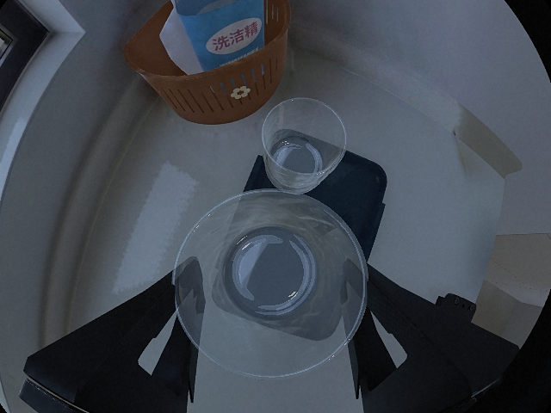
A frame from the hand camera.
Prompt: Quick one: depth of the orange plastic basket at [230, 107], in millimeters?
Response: Looks like 241 mm.

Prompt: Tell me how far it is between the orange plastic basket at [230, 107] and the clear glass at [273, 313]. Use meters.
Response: ~0.211 m

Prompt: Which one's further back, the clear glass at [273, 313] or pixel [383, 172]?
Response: Pixel [383, 172] sits farther back.

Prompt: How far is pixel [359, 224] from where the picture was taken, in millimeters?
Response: It's roughly 256 mm from the lens.

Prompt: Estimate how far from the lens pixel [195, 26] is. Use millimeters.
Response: It's roughly 147 mm from the lens.

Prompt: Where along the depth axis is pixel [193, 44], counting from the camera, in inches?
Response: The depth is 6.8 in.

